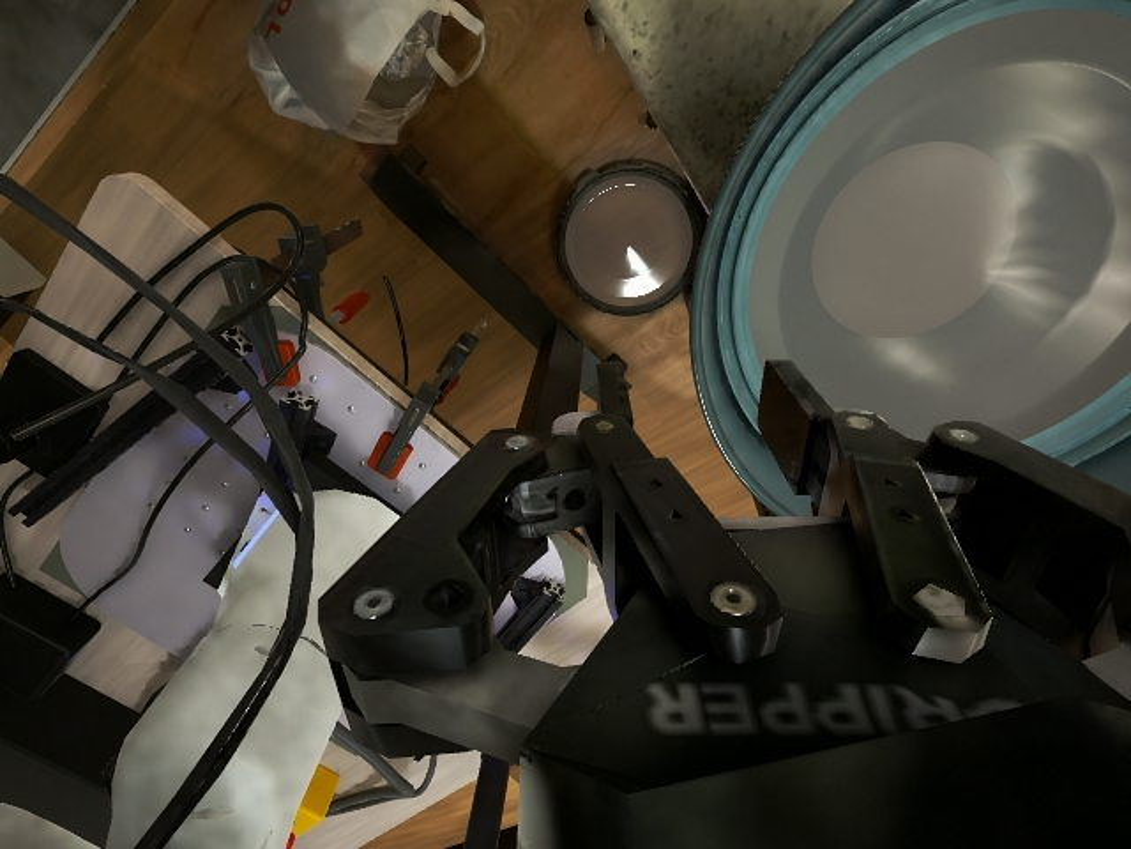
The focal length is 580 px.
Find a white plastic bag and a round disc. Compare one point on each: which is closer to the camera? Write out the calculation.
White plastic bag: pixel (343, 43), depth ≈ 79.7 cm
Round disc: pixel (601, 241), depth ≈ 120.4 cm
Comparison: 79.7 < 120.4
Closer to the camera: white plastic bag
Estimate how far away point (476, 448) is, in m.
0.117
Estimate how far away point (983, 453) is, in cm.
11.0
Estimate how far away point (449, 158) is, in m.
1.152
